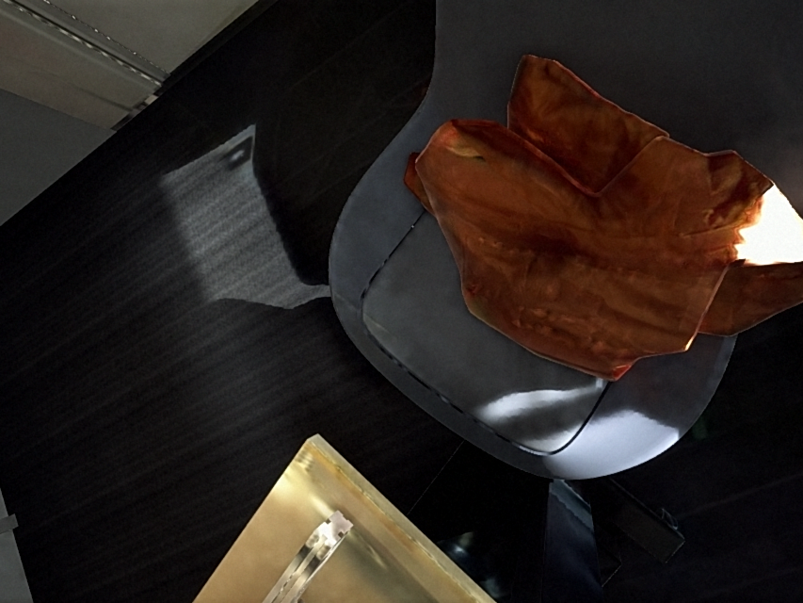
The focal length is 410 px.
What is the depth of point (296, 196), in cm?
127.7
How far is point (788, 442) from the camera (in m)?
0.920
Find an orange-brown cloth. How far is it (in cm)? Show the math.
Position in the image: (570, 269)
Edges: (425, 147), (767, 319)
Size in the image = √((767 − 425)² + (319 − 147)²) = 383 px
Physical size ≈ 49.4 cm
Depth = focal length × physical size / size in the image = 410 × 49.4 / 383 = 52.9 cm
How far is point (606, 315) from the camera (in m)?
0.576
